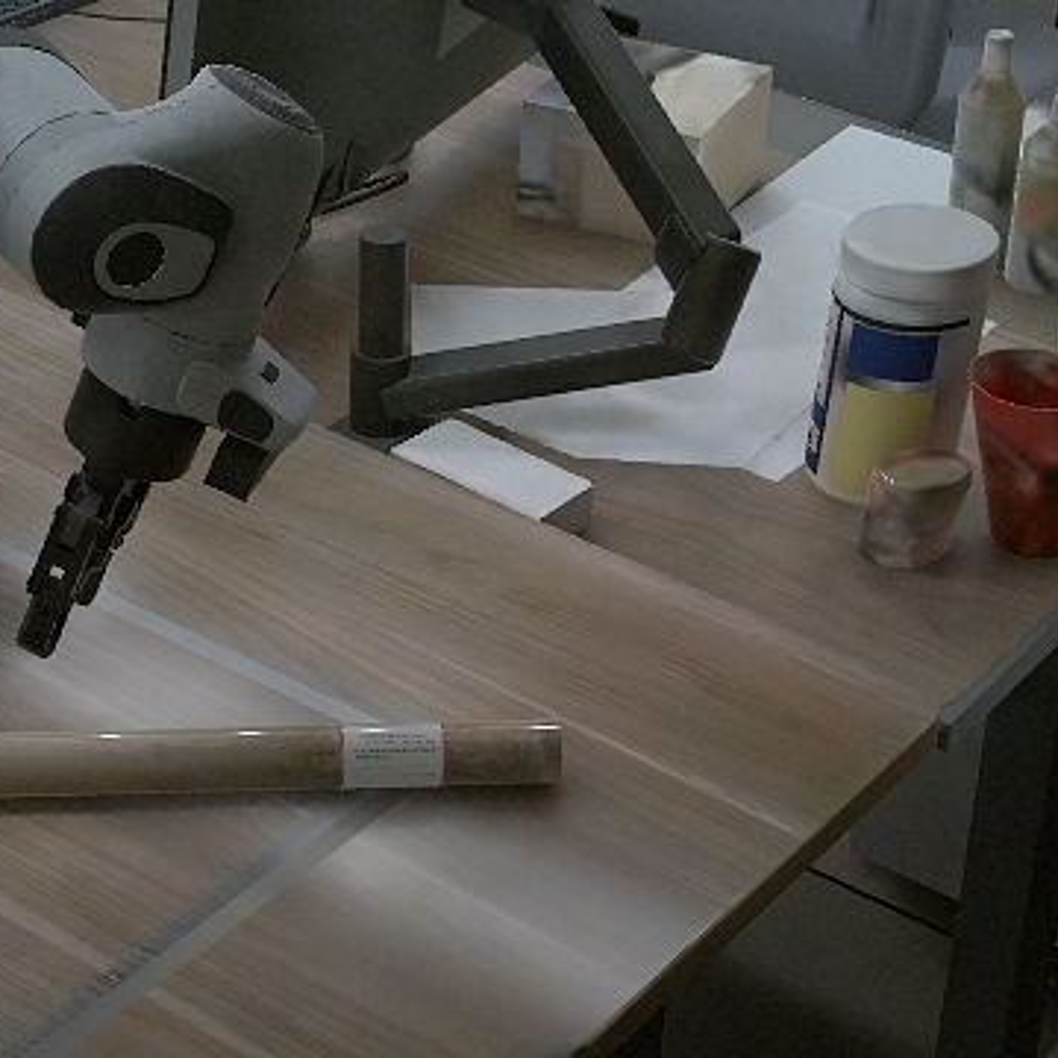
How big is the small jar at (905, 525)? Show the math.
Actual size ≈ 8.5 cm
Opposite edges: (892, 566), (931, 450)
Size in the image = √((931 - 892)² + (566 - 450)²) = 122 px
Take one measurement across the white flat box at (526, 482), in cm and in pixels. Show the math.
Actual size ≈ 14.1 cm
Opposite edges: (415, 435), (590, 510)
Size in the image = √((590 - 415)² + (510 - 435)²) = 190 px
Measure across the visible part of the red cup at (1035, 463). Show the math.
Actual size ≈ 14.5 cm
Opposite edges: (1035, 350), (1035, 557)
Size in the image = 557 - 350 = 207 px
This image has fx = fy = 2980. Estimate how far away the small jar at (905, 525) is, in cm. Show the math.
Depth = focal length × actual size / size in the image = 2980 × 8.5 / 122 = 207.6 cm
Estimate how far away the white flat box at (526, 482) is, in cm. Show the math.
Depth = focal length × actual size / size in the image = 2980 × 14.1 / 190 = 221.1 cm
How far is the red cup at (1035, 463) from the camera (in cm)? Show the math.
Depth = focal length × actual size / size in the image = 2980 × 14.5 / 207 = 208.7 cm
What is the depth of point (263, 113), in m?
1.540
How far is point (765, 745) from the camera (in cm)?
182.8
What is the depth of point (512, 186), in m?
2.545
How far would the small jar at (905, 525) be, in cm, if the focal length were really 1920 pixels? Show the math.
Depth = focal length × actual size / size in the image = 1920 × 8.5 / 122 = 133.8 cm
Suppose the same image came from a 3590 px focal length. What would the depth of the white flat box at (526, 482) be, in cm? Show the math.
Depth = focal length × actual size / size in the image = 3590 × 14.1 / 190 = 266.4 cm
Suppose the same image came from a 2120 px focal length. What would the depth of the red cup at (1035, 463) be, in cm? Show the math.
Depth = focal length × actual size / size in the image = 2120 × 14.5 / 207 = 148.5 cm
